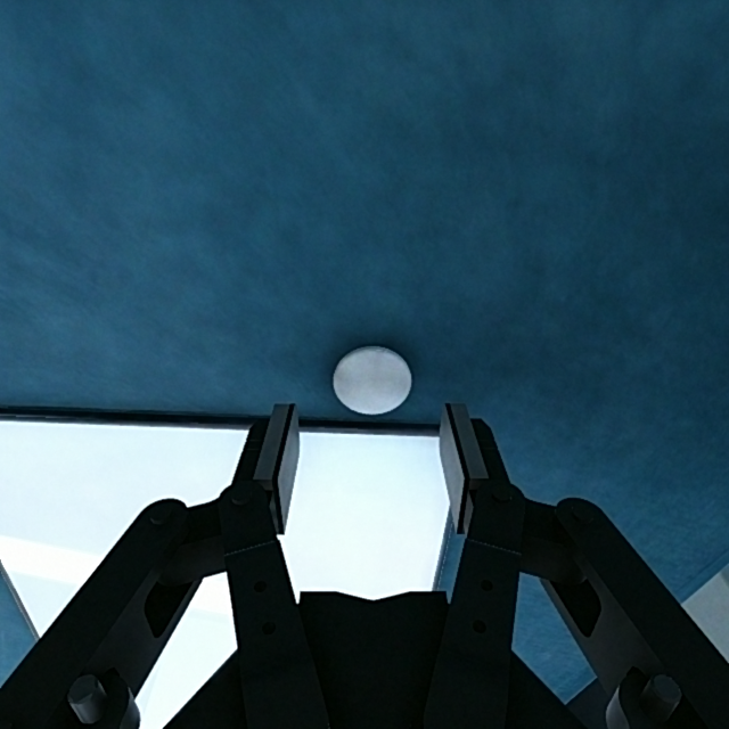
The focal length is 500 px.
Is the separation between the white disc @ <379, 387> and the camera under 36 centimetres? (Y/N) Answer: Y
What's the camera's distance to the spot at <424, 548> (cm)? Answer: approx. 24.0 centimetres
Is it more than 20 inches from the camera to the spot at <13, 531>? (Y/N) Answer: N
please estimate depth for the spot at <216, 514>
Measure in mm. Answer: approx. 127 millimetres
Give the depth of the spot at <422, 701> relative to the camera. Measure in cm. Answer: approx. 8.7 centimetres
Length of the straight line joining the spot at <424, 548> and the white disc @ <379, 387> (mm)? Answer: approx. 101 millimetres
